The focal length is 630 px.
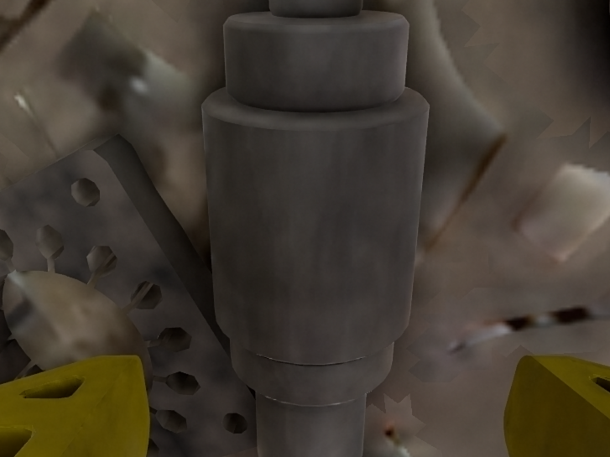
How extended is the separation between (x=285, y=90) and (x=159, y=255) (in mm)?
44

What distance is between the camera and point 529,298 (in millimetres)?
124

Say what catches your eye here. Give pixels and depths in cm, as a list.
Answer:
- brown square metal stator (92, 201): 11.5 cm
- armature (292, 74): 8.6 cm

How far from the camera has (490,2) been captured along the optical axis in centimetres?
10.3

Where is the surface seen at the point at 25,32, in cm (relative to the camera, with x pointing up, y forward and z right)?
(3.5, 11.4, -5.0)

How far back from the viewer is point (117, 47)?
111 millimetres

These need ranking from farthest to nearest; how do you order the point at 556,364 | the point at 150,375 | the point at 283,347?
the point at 150,375 → the point at 283,347 → the point at 556,364

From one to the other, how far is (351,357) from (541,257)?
0.145 ft

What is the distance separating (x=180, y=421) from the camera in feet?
0.441

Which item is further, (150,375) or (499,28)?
(150,375)

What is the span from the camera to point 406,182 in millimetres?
94

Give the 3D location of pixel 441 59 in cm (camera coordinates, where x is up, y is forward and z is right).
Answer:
(2.8, 10.8, 2.3)

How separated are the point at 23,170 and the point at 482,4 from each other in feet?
0.295

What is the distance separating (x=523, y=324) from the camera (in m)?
0.127

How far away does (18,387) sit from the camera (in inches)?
2.62

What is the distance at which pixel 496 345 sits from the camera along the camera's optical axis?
0.129m

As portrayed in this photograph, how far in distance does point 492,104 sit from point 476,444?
0.251ft

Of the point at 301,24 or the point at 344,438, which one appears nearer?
the point at 301,24
